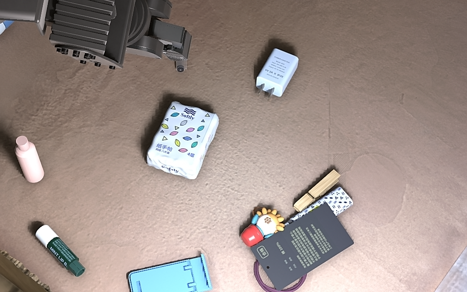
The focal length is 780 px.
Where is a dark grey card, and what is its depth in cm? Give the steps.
Location: (305, 242)
Edges: (264, 270), (340, 221)
Apparent size = √((340 - 264)² + (270 - 221)²) = 90 px
Real size ≈ 9.7 cm
Depth = focal length · real size / apparent size = 780 · 9.7 / 90 = 84.1 cm
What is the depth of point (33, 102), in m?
0.90
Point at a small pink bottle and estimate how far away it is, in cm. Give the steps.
Location: (35, 169)
Edges: (19, 162), (38, 155)
Apparent size = √((38 - 19)² + (162 - 155)²) = 20 px
Real size ≈ 2.1 cm
Depth = focal length · real size / apparent size = 780 · 2.1 / 20 = 81.9 cm
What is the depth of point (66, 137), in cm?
87.9
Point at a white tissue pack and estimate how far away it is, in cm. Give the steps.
Location: (177, 141)
Edges: (168, 172), (196, 107)
Apparent size = √((196 - 168)² + (172 - 107)²) = 71 px
Real size ≈ 8.1 cm
Depth = focal length · real size / apparent size = 780 · 8.1 / 71 = 89.0 cm
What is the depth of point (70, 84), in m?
0.92
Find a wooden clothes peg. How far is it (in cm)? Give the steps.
Location: (310, 195)
Edges: (295, 210), (338, 173)
Apparent size = √((338 - 295)² + (210 - 173)²) = 57 px
Real size ≈ 6.4 cm
Depth = focal length · real size / apparent size = 780 · 6.4 / 57 = 87.6 cm
